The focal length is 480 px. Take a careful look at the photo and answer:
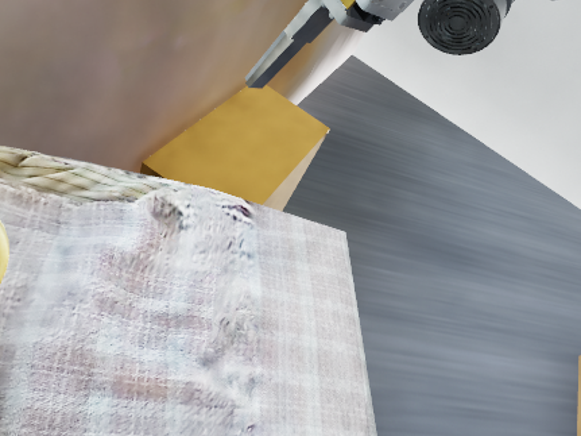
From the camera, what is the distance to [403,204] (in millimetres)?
1886

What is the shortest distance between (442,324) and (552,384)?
42.6cm

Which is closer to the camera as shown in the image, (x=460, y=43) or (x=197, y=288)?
(x=197, y=288)

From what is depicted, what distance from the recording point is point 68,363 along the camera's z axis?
12.13 inches

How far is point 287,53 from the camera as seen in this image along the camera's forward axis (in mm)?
305

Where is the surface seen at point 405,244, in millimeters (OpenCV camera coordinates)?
(413, 101, 1733)

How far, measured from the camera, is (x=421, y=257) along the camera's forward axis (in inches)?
67.92

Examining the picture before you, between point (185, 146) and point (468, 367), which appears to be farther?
point (468, 367)

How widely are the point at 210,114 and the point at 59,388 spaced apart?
871 millimetres

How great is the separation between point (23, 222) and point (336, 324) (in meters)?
0.268

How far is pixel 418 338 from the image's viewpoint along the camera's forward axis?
4.828 feet

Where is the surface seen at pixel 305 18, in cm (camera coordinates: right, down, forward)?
(0.8, -11.3, 28.2)

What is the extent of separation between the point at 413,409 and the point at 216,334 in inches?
43.70

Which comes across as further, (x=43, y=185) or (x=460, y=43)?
(x=460, y=43)

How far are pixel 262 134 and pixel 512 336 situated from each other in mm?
1157

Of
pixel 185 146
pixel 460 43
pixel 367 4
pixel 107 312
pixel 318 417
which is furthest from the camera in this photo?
pixel 185 146

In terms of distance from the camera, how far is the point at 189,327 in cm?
35.0

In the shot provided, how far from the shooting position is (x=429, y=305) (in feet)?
5.191

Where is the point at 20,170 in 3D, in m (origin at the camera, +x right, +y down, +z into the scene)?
(-0.223, -0.038, 0.393)

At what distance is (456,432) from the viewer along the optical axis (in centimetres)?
130.2

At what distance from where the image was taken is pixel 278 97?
1248 millimetres

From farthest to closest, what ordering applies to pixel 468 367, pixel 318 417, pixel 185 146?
pixel 468 367 > pixel 185 146 > pixel 318 417

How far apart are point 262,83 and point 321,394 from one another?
23.7 centimetres
